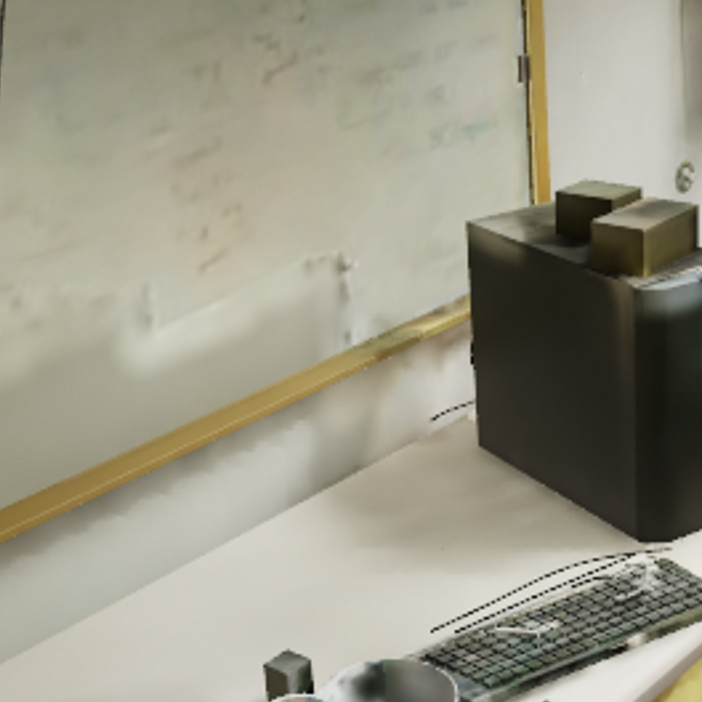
Operator: Where along the depth axis is the keyboard @ (559, 652), counting from the camera? Use a full sentence.
Robot: The estimated depth of the keyboard @ (559, 652) from the camera is 2.0 meters.
Operator: Is the camera more than 1 meter away from the spot at pixel (158, 567)?
Robot: yep
Operator: What's the depth to the computer @ (578, 402)? Use a full sentence.
Robot: In camera coordinates, the computer @ (578, 402) has a depth of 2.4 meters.
Operator: What is the distance between the dark box @ (631, 235) and the keyboard @ (559, 652), measured point to point? Tell me briefly.
Robot: Straight-line distance, the dark box @ (631, 235) to the keyboard @ (559, 652): 0.6 meters.
